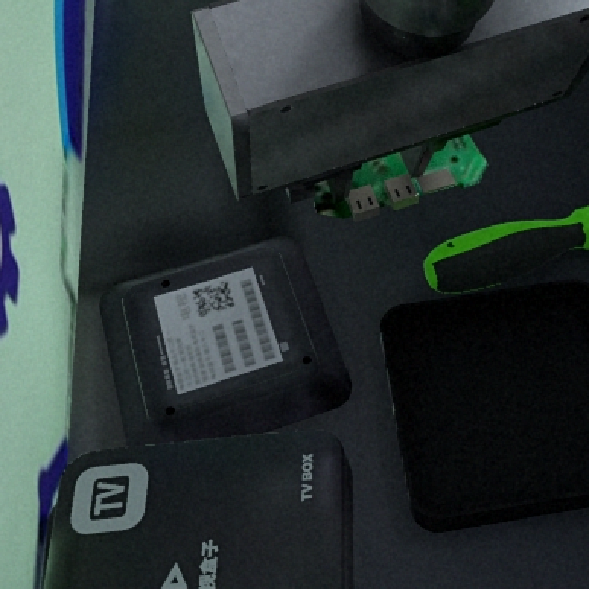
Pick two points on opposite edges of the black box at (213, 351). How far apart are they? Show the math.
Actual span ≈ 10.8 cm
Opposite edges: (114, 381), (327, 317)
Span in the image = √((327 − 114)² + (381 − 317)²) = 222 px
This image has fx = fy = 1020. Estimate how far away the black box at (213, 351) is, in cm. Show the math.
Depth = focal length × actual span / span in the image = 1020 × 10.8 / 222 = 49.6 cm
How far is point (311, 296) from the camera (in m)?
0.53
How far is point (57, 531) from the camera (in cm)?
38.4
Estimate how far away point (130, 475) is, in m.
0.40
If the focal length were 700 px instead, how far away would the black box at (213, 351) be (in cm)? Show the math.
Depth = focal length × actual span / span in the image = 700 × 10.8 / 222 = 34.1 cm
